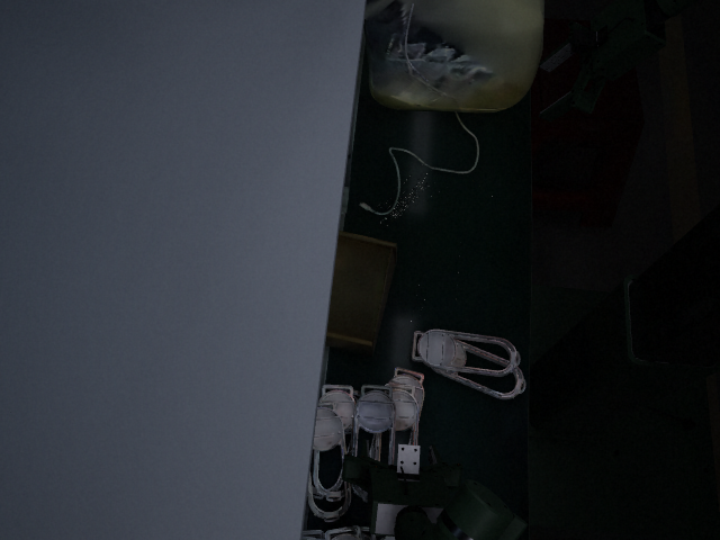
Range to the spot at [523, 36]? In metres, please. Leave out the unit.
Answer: 1.193
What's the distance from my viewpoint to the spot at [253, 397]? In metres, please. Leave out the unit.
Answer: 0.614
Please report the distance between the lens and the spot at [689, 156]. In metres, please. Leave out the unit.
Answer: 2.264
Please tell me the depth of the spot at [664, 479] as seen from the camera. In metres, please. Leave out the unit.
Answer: 1.551
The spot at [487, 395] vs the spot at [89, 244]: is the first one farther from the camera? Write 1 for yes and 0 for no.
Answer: 1
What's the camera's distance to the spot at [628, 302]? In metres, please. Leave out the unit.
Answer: 1.113
